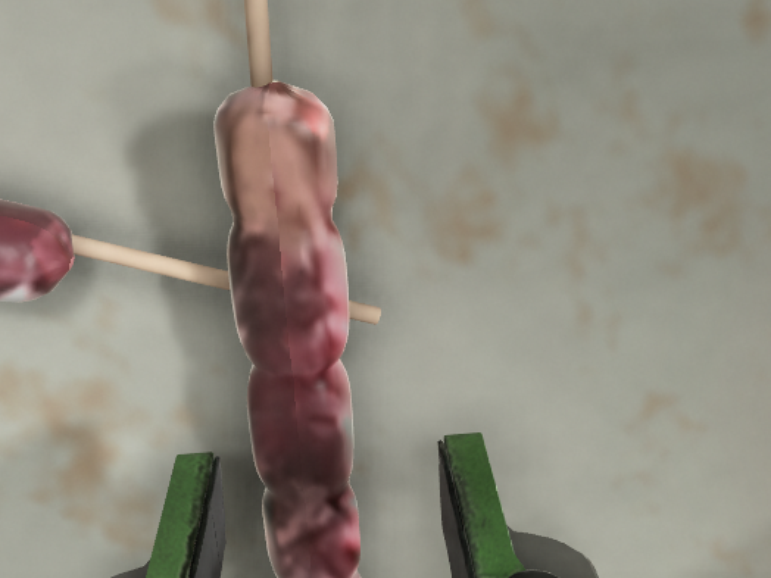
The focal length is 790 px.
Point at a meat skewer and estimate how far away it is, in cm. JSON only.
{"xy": [267, 190], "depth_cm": 14.6}
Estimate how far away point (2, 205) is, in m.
0.163
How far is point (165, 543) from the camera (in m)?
0.129
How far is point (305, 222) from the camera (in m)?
0.152
